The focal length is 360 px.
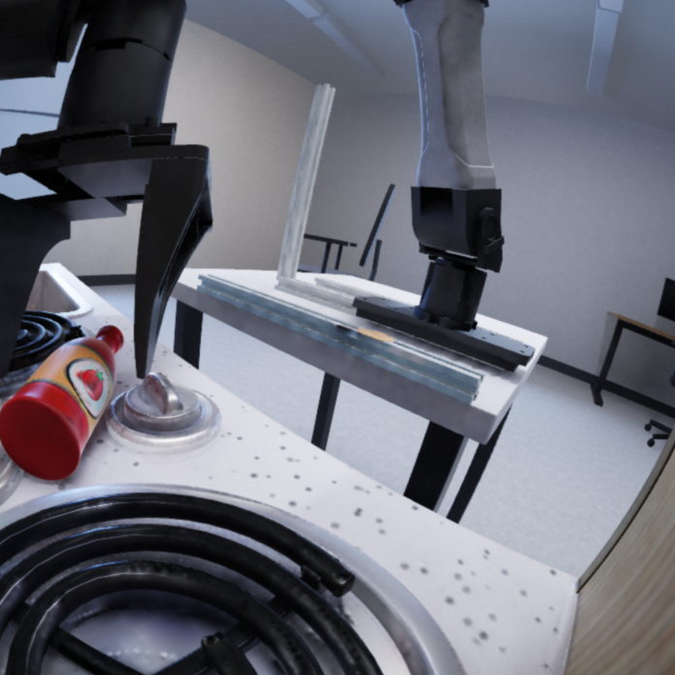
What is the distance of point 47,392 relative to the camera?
0.09 m

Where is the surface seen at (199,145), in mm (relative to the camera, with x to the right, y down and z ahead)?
(-50, -69, 111)

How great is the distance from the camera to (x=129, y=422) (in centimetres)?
13.0

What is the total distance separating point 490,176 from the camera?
292 millimetres

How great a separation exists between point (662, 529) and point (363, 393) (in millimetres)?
1721

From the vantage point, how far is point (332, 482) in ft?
0.44

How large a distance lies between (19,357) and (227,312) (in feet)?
0.85

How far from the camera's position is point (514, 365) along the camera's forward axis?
0.30m

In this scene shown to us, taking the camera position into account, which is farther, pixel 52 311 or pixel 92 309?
pixel 52 311

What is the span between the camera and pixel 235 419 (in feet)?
0.54

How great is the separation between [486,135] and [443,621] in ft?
1.18

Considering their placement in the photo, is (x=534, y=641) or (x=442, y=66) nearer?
(x=534, y=641)

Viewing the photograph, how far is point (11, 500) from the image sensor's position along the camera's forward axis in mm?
74

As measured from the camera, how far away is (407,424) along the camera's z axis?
4.989 feet

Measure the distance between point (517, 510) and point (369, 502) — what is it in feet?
3.90

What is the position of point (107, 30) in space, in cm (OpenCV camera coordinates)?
(-11.1, -15.0, 10.4)

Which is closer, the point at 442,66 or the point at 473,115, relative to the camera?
the point at 442,66

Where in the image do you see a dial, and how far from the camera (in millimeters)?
(156, 400), 138 millimeters

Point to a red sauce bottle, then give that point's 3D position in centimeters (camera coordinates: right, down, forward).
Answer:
(51, 429), at (-8.9, 2.8, 8.5)
